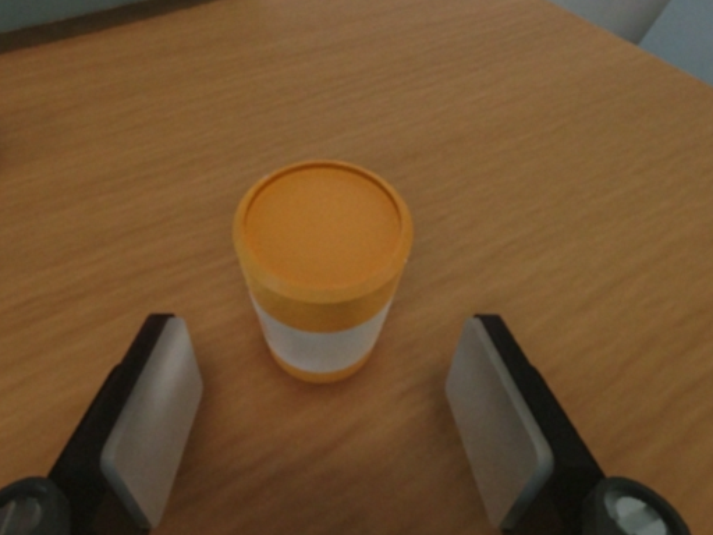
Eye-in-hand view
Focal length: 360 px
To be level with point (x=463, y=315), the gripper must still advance 3.4cm.
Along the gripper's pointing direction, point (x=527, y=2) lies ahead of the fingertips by 28.3cm.
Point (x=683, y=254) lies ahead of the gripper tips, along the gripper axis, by 6.2cm.
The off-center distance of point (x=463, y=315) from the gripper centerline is 5.7cm right.
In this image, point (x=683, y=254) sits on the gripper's right.
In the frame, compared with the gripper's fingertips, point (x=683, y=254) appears higher.
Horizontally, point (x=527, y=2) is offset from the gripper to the right.
